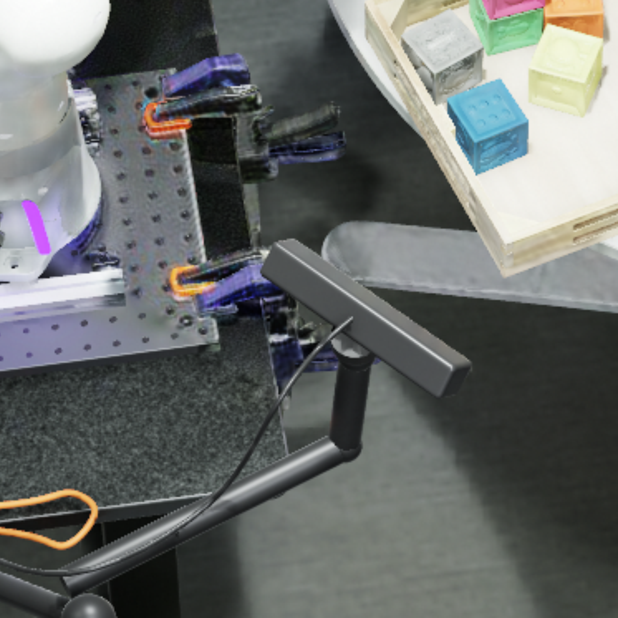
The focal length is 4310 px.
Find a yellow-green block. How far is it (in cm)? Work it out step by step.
Location: (559, 62)
Endpoints: (554, 109), (575, 31)
Span in pixels = √((575 − 554)² + (109 − 31)²) = 81 px
Actual span ≈ 7.2 cm
Distance = focal length × actual span ÷ span in pixels = 4310 × 7.2 ÷ 81 = 383.1 cm
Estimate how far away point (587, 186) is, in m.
3.835
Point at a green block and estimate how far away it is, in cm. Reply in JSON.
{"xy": [532, 27], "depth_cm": 391.1}
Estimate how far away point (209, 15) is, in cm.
393.6
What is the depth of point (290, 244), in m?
3.207
